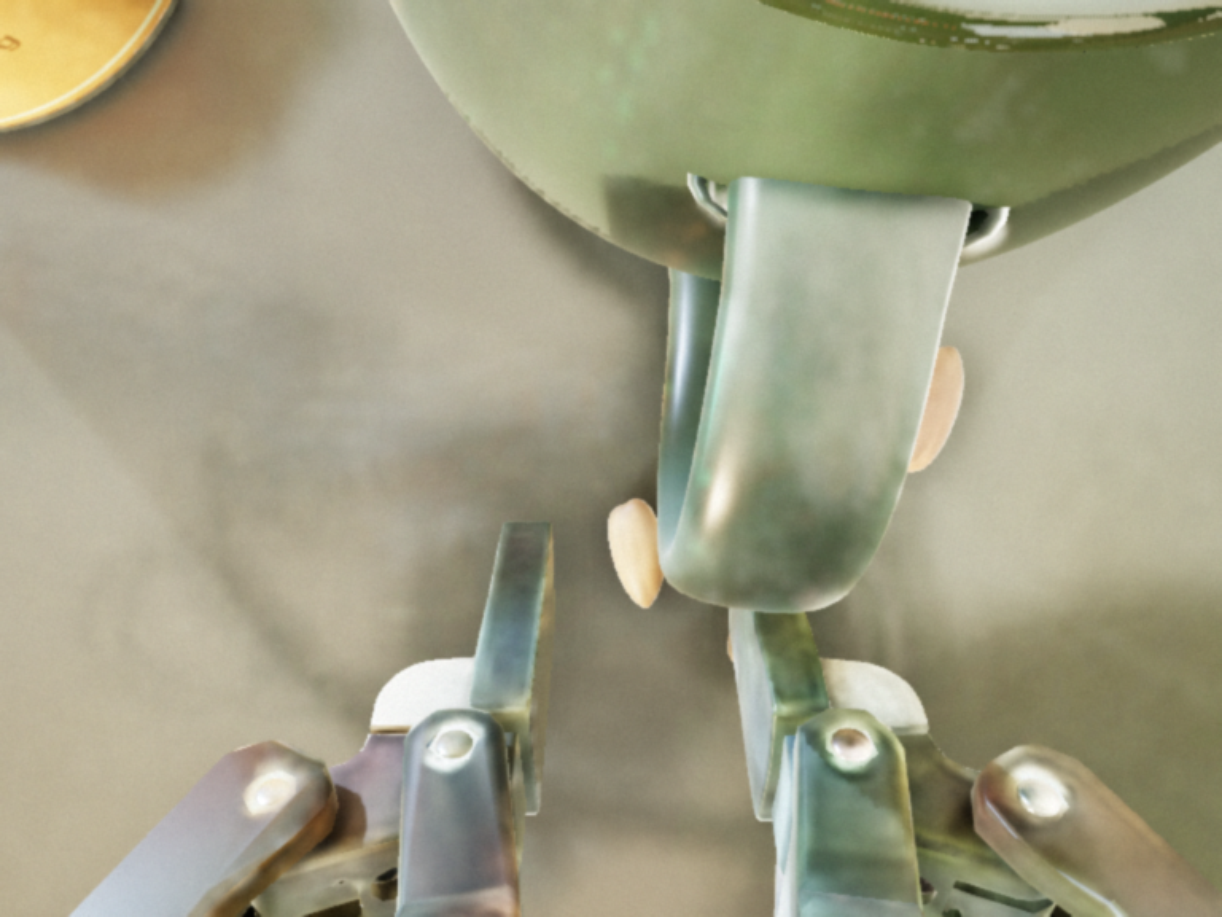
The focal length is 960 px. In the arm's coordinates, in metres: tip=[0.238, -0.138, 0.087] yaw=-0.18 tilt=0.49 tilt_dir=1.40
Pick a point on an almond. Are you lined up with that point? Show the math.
Almond: pixel (637, 545)
Spot straight below the gripper: (637, 553)
Gap right in the image ≈ 0.001 m
Gap up in the image ≈ 0.002 m
Image right, in the arm's axes = (cos(yaw), sin(yaw)) = (cos(-0.18), sin(-0.18)) = (0.984, -0.179)
Image up, in the arm's axes = (-sin(yaw), cos(yaw)) = (0.179, 0.984)
Move = gap right * image right + gap up * image up = 0.001 * (0.984, -0.179) + 0.002 * (0.179, 0.984) = (0.001, 0.002) m
Target = tip + move = (0.238, -0.138) + (0.001, 0.002) = (0.239, -0.136) m
Length of the move = sqrt(0.001^2 + 0.002^2) = 0.002 m
Lined up (within 0.02 m)? 0.002 < 0.02, so yes
